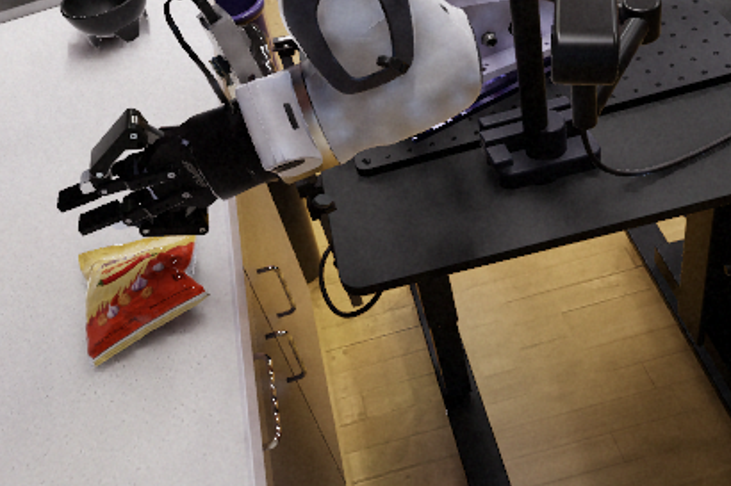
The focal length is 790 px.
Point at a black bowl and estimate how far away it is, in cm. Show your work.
Position in the image: (118, 11)
Endpoints: (62, 15), (145, 1)
Size in pixels = √((145 − 62)² + (15 − 1)²) = 84 px
Real size ≈ 11.1 cm
Depth = focal length × real size / size in pixels = 790 × 11.1 / 84 = 104.4 cm
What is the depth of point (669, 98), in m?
0.867
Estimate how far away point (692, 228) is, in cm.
129.0
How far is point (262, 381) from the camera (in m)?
0.884
